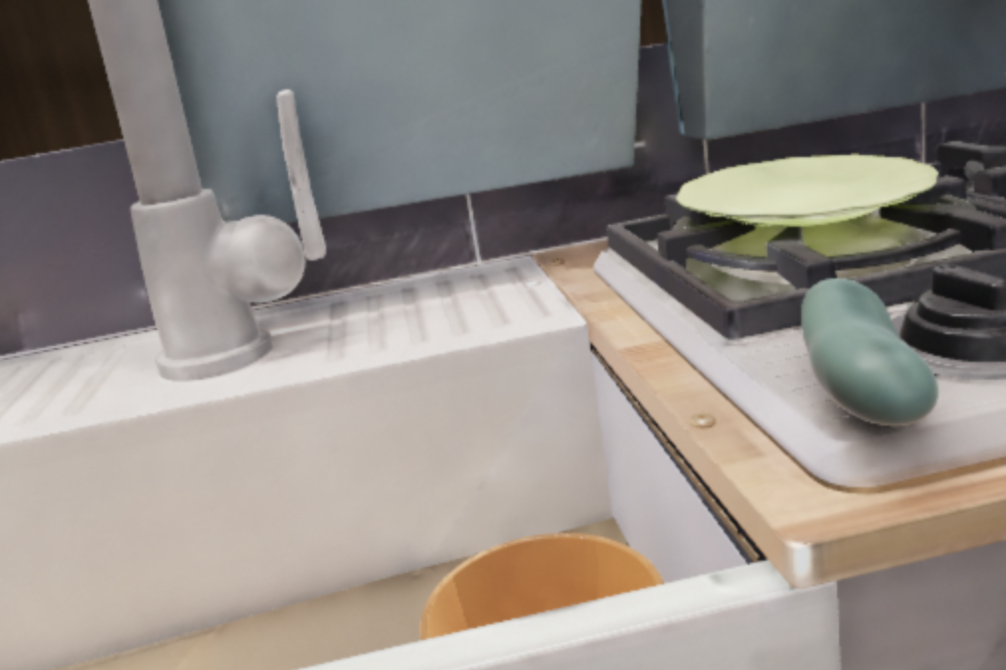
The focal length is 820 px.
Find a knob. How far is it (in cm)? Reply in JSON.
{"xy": [993, 321], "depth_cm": 22.4}
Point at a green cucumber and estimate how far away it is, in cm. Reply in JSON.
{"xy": [839, 336], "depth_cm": 20.4}
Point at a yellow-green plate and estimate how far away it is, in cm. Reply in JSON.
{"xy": [832, 191], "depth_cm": 33.3}
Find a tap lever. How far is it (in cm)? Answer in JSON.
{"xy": [263, 255], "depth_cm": 34.8}
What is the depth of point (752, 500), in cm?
20.2
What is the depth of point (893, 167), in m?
0.34
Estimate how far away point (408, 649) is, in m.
0.19
